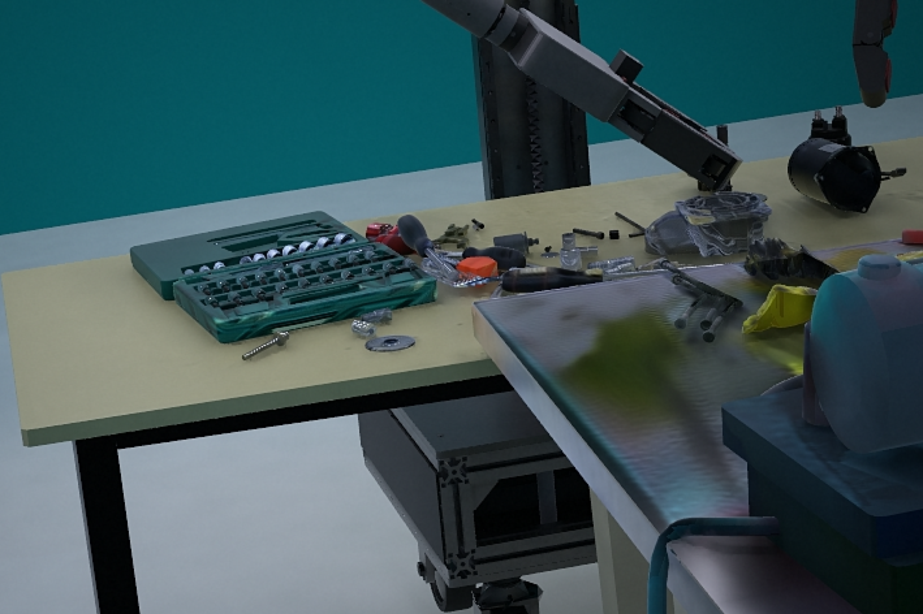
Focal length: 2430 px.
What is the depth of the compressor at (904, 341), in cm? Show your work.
Actual size ≈ 12.3 cm
Endpoints: (904, 260), (904, 446)
Size in pixels = 446 - 260 = 186 px
Distance from the camera = focal length × actual size / size in pixels = 2430 × 12.3 / 186 = 160.7 cm
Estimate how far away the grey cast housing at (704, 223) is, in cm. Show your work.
Actual size ≈ 12.0 cm
Endpoints: (650, 223), (762, 223)
Size in pixels = 762 - 650 = 112 px
Distance from the camera = focal length × actual size / size in pixels = 2430 × 12.0 / 112 = 260.4 cm
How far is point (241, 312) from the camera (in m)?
2.51
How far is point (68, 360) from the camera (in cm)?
249.4
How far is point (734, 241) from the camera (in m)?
2.61
